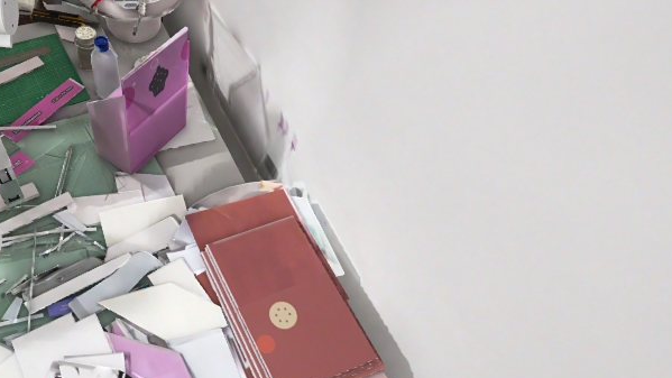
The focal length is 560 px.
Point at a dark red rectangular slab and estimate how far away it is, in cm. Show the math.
Location: (298, 334)
Edge pixels: (244, 324), (333, 281)
Size in pixels = √((333 − 244)² + (324 − 281)²) = 99 px
Real size ≈ 19.1 cm
Distance from the camera = focal length × real size / size in pixels = 560 × 19.1 / 99 = 108.0 cm
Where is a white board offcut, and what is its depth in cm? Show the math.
Location: (186, 317)
Edge pixels: (156, 285), (167, 339)
Size in pixels = √((167 − 156)² + (339 − 285)²) = 55 px
Real size ≈ 10.7 cm
Distance from the camera = focal length × real size / size in pixels = 560 × 10.7 / 55 = 108.9 cm
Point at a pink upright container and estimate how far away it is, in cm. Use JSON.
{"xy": [135, 123], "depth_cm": 108.0}
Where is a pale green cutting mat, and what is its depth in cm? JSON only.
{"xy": [86, 178], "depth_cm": 118.7}
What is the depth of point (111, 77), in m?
1.238
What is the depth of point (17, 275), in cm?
106.6
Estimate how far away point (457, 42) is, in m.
0.696
